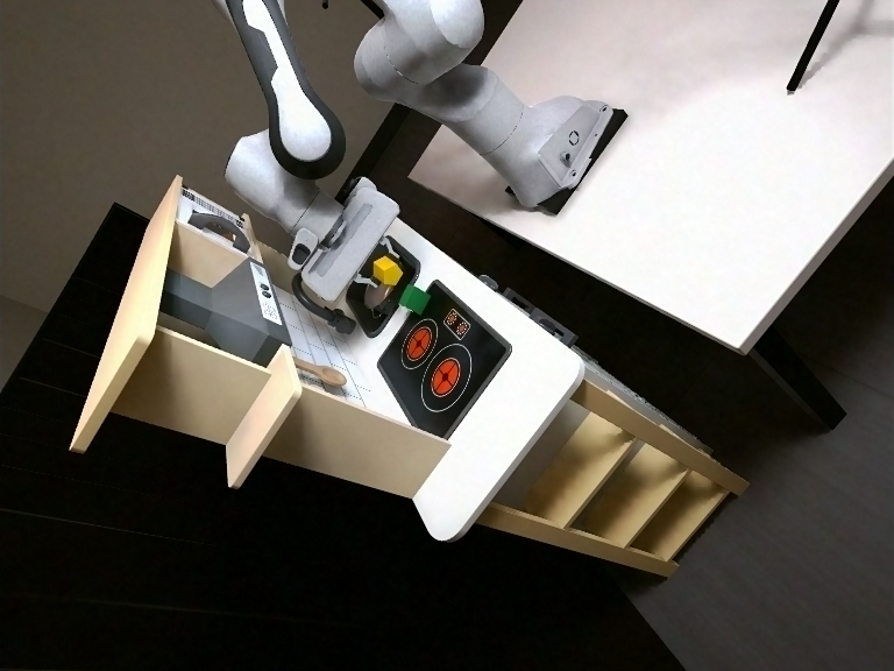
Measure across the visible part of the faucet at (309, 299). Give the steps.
Physical size ≈ 11.2 cm
Edge pixels: (292, 278), (328, 321)
Apparent size = sqrt((328 - 292)^2 + (321 - 278)^2) = 56 px
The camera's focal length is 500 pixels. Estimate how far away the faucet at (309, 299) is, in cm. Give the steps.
Distance from the camera = focal length * physical size / apparent size = 500 * 11.2 / 56 = 100.0 cm
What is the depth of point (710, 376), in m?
1.023
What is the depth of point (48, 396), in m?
1.448
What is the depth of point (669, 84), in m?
0.821
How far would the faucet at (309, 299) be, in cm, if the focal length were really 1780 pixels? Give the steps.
Distance from the camera = focal length * physical size / apparent size = 1780 * 11.2 / 56 = 356.0 cm
